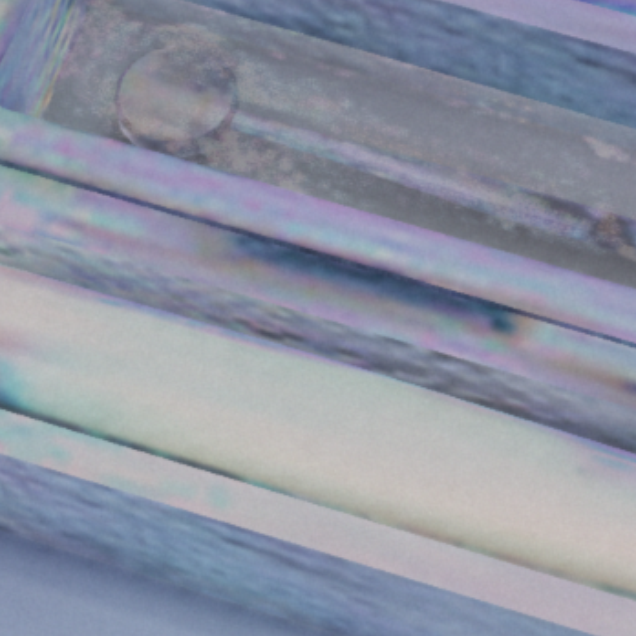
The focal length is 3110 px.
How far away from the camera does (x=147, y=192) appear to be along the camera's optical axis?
0.535m

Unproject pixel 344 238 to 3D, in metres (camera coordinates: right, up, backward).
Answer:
(0.005, 0.014, -0.529)

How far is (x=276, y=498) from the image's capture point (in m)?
0.505

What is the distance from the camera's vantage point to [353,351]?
0.527m

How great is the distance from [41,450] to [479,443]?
7.2cm

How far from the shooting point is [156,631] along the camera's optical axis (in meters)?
0.526

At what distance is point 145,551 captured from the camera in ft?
1.715

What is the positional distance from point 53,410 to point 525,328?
0.080 metres

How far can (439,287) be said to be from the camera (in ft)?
1.720

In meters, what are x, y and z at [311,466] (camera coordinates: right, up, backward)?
(-0.001, -0.024, -0.511)

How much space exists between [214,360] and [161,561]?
3.6 centimetres

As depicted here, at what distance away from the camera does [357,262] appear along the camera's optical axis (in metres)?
0.527

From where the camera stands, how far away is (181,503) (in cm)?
50.5

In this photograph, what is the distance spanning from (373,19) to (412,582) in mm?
117

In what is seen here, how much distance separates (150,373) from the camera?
0.516 meters

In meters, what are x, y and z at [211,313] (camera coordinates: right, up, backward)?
(-0.018, 0.001, -0.533)
